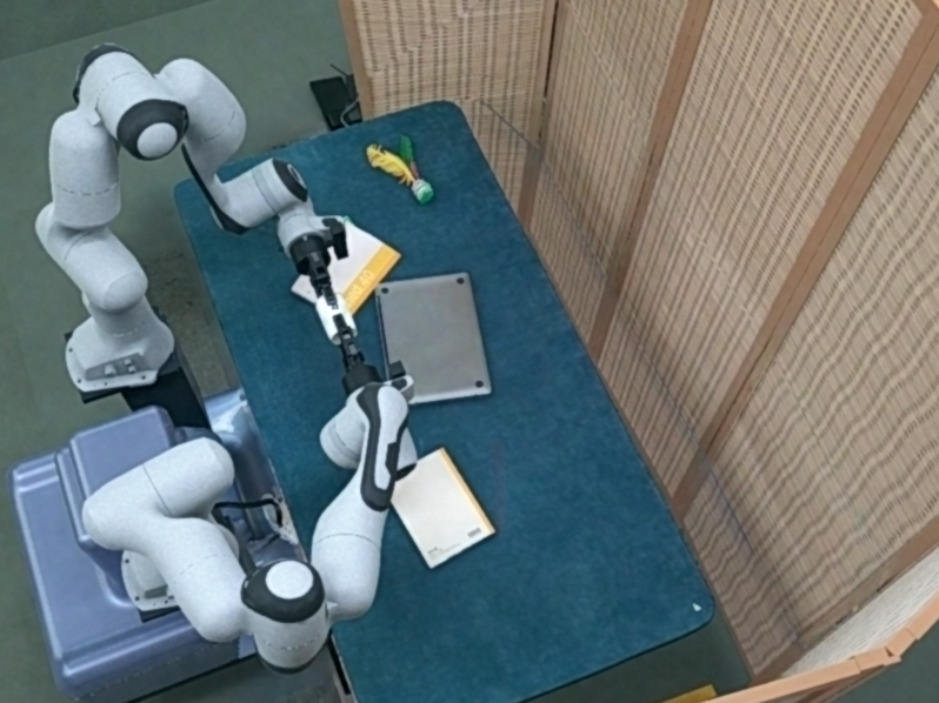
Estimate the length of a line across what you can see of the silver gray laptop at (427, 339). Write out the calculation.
Actual size ≈ 21.0 cm
Edges: (382, 346), (479, 332)
Apparent size = sqrt((479 - 382)^2 + (346 - 332)^2) = 98 px
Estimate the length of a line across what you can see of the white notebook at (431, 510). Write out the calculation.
Actual size ≈ 14.5 cm
Edges: (405, 526), (468, 489)
Apparent size = sqrt((468 - 405)^2 + (526 - 489)^2) = 73 px
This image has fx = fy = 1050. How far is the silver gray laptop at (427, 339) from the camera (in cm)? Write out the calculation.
Depth = focal length * actual size / apparent size = 1050 * 21.0 / 98 = 225.0 cm
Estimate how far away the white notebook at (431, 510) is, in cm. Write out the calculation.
Depth = focal length * actual size / apparent size = 1050 * 14.5 / 73 = 208.6 cm
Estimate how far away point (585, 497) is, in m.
2.10
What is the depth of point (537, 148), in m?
2.87
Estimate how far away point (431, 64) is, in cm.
257.9
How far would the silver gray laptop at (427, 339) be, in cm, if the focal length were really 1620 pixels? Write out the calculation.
Depth = focal length * actual size / apparent size = 1620 * 21.0 / 98 = 347.1 cm
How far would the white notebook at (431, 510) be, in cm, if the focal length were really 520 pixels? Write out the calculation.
Depth = focal length * actual size / apparent size = 520 * 14.5 / 73 = 103.3 cm
